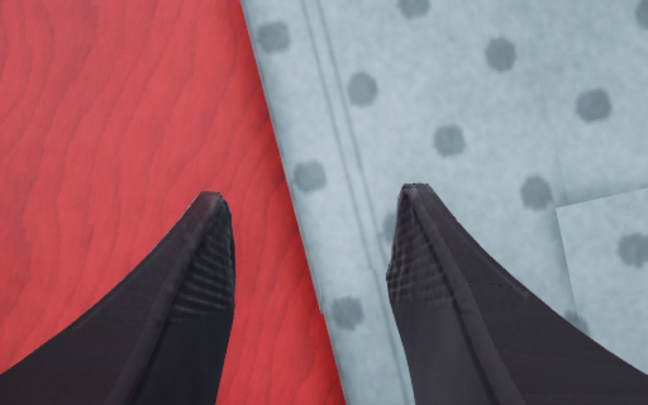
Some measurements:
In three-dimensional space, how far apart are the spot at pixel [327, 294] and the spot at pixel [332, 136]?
0.039 m

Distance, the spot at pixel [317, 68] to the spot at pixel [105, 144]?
0.059 m

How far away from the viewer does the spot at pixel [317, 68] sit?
0.150 m

